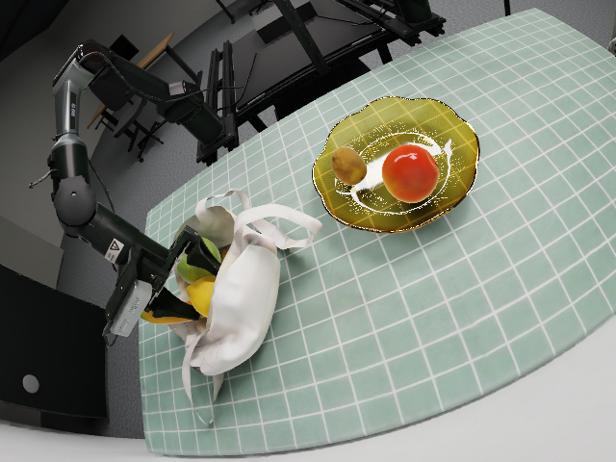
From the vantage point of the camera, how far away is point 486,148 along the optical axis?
0.363m

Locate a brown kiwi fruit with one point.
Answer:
(354,166)

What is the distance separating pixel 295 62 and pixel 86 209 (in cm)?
71.0

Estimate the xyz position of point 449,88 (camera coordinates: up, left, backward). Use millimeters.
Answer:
(258, -255, -441)

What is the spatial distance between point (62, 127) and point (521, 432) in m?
0.544

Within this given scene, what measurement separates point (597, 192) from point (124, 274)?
1.998 ft

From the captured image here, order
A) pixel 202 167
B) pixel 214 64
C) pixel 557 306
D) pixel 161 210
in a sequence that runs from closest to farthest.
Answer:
pixel 557 306, pixel 161 210, pixel 214 64, pixel 202 167

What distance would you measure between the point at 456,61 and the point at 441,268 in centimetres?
42.7

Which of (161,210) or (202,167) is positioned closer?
(161,210)

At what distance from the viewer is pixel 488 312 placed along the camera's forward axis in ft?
0.919

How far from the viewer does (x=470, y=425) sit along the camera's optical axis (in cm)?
16.0

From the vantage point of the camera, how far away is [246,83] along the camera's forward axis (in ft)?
2.718

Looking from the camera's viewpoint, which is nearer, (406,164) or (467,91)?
(406,164)

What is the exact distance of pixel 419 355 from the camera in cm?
29.8

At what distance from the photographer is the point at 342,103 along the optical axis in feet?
1.798

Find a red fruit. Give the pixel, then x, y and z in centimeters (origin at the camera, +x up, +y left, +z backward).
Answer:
(406, 167), at (7.4, -11.6, -32.4)

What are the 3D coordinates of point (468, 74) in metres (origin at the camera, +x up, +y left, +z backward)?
(0.292, -0.300, -0.434)

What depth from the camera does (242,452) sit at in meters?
0.328

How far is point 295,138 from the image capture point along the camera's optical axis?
564 mm
